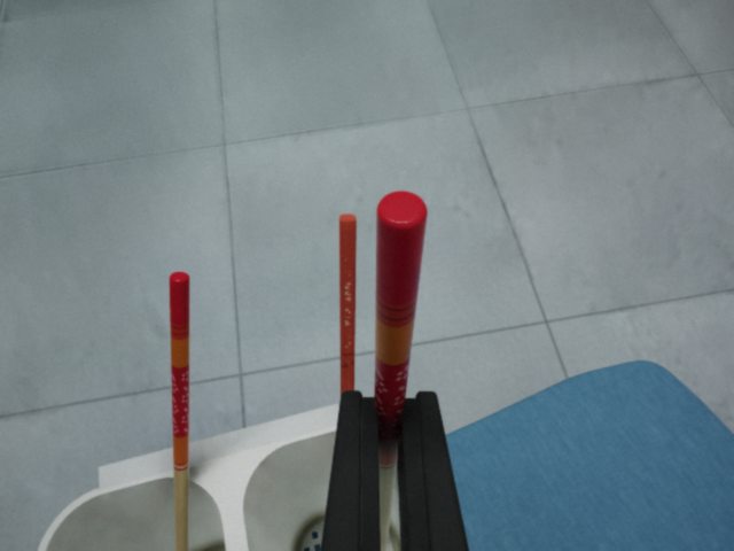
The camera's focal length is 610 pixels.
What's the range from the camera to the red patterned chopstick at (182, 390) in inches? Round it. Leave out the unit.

8

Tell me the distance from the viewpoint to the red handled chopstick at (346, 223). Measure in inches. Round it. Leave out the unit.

8

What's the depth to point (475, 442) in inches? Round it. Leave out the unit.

15

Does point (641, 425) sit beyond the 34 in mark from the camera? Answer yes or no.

no

